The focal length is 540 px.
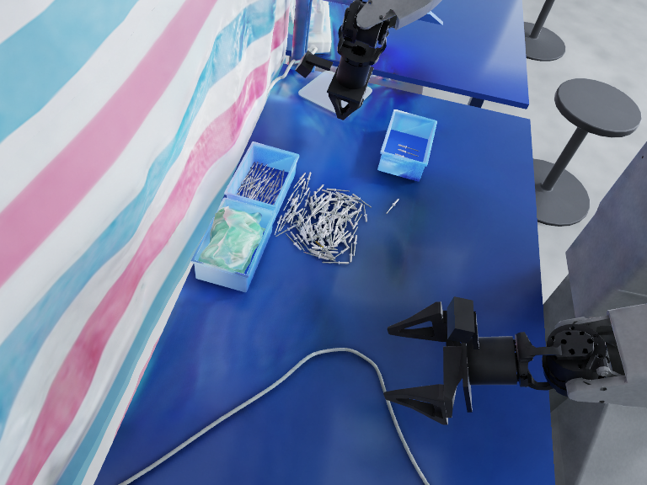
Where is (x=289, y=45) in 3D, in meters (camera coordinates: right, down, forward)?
(-0.085, -0.489, 1.344)

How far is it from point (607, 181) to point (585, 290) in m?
1.67

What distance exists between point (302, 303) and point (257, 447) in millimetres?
240

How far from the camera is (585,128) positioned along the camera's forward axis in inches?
71.66

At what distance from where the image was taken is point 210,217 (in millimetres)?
1075

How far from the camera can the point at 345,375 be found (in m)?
0.81

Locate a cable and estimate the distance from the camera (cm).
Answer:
[239, 407], 75.0 cm

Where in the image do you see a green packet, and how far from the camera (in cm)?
(227, 217), 88.8 cm

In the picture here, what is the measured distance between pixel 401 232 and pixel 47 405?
2.071 feet

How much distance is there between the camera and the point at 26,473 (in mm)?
632

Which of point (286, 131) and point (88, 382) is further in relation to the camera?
point (286, 131)

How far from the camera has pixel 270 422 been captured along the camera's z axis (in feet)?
2.48

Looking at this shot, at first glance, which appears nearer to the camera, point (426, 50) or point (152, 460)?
point (152, 460)

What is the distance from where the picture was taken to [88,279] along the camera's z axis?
27.08 inches

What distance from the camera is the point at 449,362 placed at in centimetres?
63.3

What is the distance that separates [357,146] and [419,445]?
0.62 meters

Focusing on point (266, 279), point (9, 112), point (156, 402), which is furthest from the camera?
point (266, 279)

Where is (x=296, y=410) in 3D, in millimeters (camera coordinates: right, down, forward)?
(-38, 240, 772)

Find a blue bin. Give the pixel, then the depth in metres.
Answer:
(287, 159), 1.040 metres

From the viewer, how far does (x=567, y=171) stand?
231.7 centimetres
